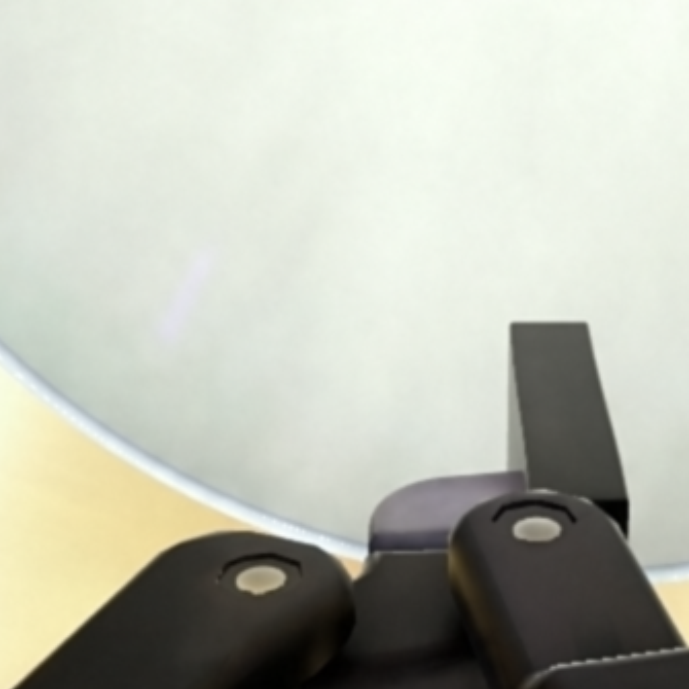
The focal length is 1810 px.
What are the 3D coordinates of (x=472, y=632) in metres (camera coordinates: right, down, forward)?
(0.008, 0.018, 0.117)

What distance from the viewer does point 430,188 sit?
24.1 centimetres

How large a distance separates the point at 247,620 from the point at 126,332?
106 mm

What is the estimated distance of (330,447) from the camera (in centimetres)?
21.9

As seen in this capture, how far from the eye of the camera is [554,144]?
24.4cm

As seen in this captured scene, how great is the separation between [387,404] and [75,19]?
6.1cm

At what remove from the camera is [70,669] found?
11.0cm

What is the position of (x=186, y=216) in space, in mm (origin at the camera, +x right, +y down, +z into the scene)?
(-20, -16, 227)

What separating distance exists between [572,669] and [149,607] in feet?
0.10

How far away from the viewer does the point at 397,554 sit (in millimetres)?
132

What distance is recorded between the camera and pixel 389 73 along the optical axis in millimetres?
245

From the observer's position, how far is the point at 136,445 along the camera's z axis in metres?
0.21

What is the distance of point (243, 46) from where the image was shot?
0.24 metres

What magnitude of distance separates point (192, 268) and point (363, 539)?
0.132ft

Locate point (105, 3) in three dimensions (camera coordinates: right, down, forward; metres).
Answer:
(-0.030, -0.043, 0.227)

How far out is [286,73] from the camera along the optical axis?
0.787 feet
